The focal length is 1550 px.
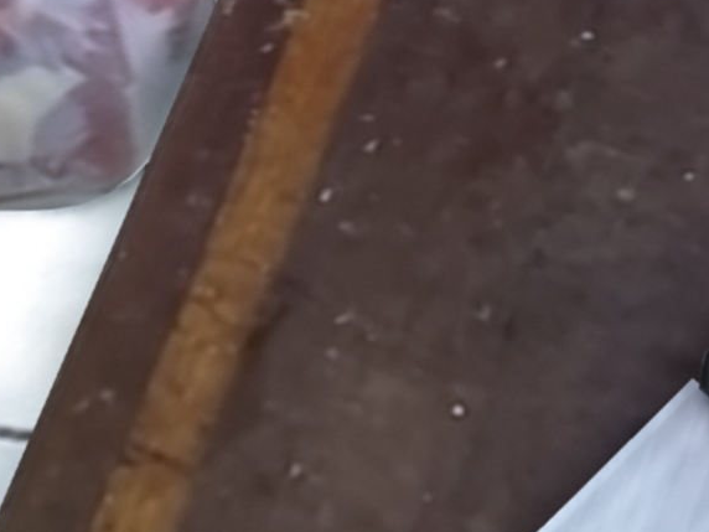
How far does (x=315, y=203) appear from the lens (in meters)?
0.416

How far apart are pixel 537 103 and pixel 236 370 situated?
108 millimetres

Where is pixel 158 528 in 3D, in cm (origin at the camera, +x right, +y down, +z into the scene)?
(-4.6, 6.2, 37.2)

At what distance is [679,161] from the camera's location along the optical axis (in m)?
0.394

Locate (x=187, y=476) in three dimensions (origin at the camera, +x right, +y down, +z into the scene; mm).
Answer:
(-40, 51, 378)

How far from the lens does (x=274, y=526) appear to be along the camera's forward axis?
0.364 m

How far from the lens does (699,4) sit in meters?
0.423

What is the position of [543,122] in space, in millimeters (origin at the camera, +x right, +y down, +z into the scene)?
(50, -38, 413)

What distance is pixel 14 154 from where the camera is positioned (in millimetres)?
465

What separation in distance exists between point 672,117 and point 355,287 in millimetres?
94

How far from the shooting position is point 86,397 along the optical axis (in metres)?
0.399

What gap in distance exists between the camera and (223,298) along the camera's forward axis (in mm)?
406

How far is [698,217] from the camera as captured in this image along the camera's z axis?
15.09 inches

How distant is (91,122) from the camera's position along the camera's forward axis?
1.529 feet
